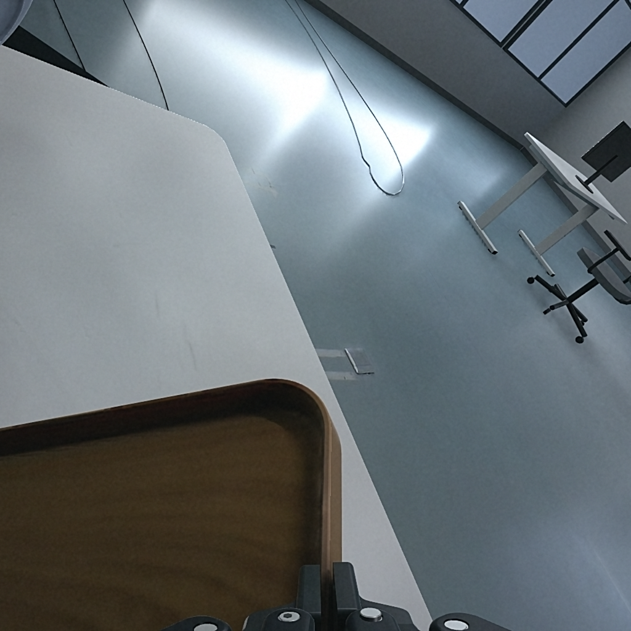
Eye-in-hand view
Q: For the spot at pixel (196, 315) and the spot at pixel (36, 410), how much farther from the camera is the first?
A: My estimate is 0.175 metres.
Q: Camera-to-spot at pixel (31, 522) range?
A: I'd estimate 0.233 metres.
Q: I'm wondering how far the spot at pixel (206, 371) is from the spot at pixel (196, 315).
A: Roughly 0.074 metres.
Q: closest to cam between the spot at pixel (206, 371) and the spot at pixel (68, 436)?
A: The spot at pixel (68, 436) is in front.
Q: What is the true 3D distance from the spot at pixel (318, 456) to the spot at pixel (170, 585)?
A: 0.070 metres or so.
